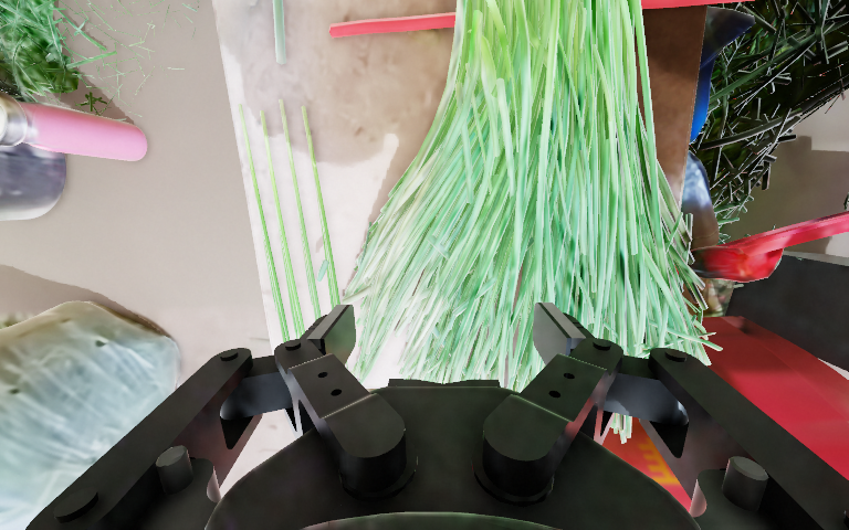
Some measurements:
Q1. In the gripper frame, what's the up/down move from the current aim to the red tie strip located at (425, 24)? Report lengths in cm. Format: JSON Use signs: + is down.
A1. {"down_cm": -20.1}

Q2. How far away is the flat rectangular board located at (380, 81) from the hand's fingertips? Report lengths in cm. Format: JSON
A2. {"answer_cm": 24.3}

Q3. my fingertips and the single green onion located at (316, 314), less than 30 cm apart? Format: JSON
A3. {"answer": true}

